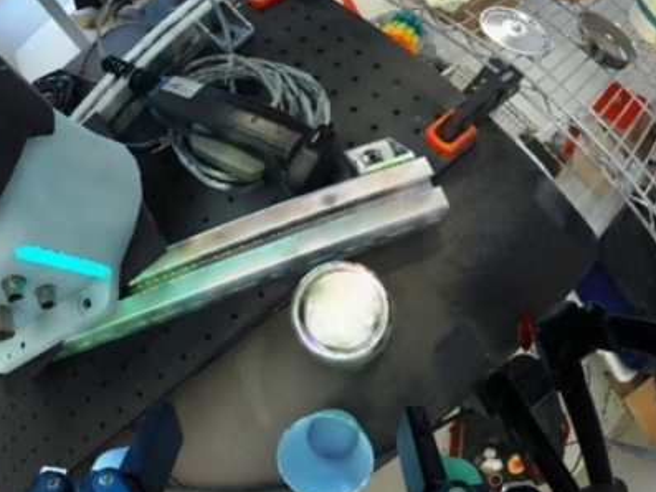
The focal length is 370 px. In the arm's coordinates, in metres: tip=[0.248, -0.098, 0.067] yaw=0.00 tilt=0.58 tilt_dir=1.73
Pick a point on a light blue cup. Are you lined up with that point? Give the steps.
Light blue cup: pixel (313, 461)
Where the gripper would land: (318, 380)
Offset right in the picture ~ -0.002 m
Offset up in the picture ~ -0.056 m
Picture right, in the arm's axes = (cos(yaw), sin(yaw)) = (cos(0.00), sin(0.00)) = (1.000, 0.000)
Picture up, in the arm's axes = (-sin(yaw), cos(yaw)) = (0.000, 1.000)
Move = offset right * picture right + offset up * picture up = -0.002 * (1.000, 0.000) + (-0.056) * (0.000, 1.000) = (-0.002, -0.056) m
New position = tip + move = (0.248, -0.098) + (-0.002, -0.056) = (0.246, -0.154) m
Distance to move = sqrt((-0.002)**2 + (-0.056)**2) = 0.056 m
Lined up (within 0.02 m)? 0.056 >= 0.02, so no
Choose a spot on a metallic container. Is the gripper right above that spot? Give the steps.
Metallic container: pixel (344, 332)
Where the gripper would land: (318, 380)
Offset right in the picture ~ 0.021 m
Offset up in the picture ~ 0.031 m
Picture right, in the arm's axes = (cos(yaw), sin(yaw)) = (cos(0.00), sin(0.00)) = (1.000, 0.000)
Picture up, in the arm's axes = (-sin(yaw), cos(yaw)) = (0.000, 1.000)
Move = offset right * picture right + offset up * picture up = 0.021 * (1.000, 0.000) + 0.031 * (0.000, 1.000) = (0.021, 0.031) m
New position = tip + move = (0.248, -0.098) + (0.021, 0.031) = (0.269, -0.067) m
Distance to move = sqrt(0.021**2 + 0.031**2) = 0.037 m
Lined up (within 0.02 m)? 0.037 >= 0.02, so no
